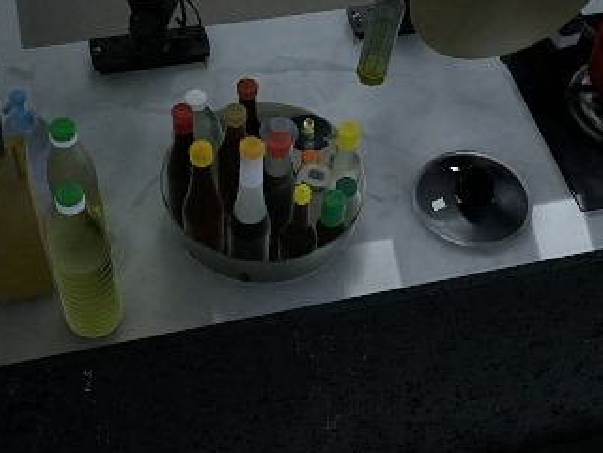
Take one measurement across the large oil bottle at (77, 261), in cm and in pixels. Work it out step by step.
True size: about 7.1 cm
Edges: (54, 267), (110, 253)
Size in the image = sqrt((110 - 54)^2 + (267 - 253)^2) = 58 px
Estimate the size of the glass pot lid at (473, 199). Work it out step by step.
True size: about 19.1 cm
Edges: (413, 199), (531, 199)
Size in the image = 531 - 413 = 118 px
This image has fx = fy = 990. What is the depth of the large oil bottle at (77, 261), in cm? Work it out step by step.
Distance = focal length * true size / size in the image = 990 * 7.1 / 58 = 121.2 cm
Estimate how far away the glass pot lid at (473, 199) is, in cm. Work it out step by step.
Distance = focal length * true size / size in the image = 990 * 19.1 / 118 = 160.2 cm
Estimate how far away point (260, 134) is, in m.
1.39
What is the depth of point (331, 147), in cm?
156.5
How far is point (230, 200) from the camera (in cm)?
145.4
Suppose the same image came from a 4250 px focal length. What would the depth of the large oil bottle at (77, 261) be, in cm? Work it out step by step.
Distance = focal length * true size / size in the image = 4250 * 7.1 / 58 = 520.3 cm
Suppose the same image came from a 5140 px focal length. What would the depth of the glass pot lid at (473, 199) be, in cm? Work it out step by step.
Distance = focal length * true size / size in the image = 5140 * 19.1 / 118 = 832.0 cm
